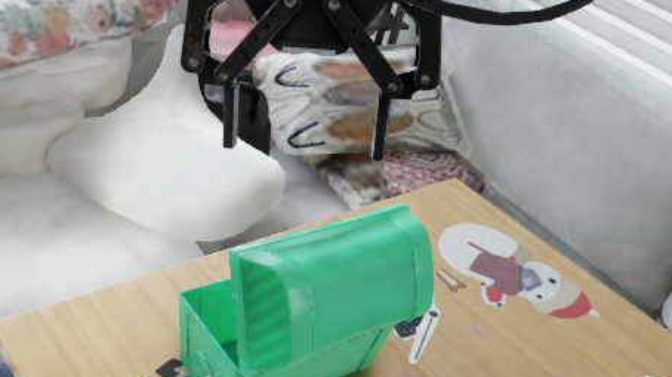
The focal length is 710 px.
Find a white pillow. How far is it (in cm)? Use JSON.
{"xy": [139, 181], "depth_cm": 143.1}
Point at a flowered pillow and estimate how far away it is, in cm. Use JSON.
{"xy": [51, 14], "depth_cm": 139.8}
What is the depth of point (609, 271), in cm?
154.8
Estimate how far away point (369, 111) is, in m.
1.634
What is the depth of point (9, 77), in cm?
144.8
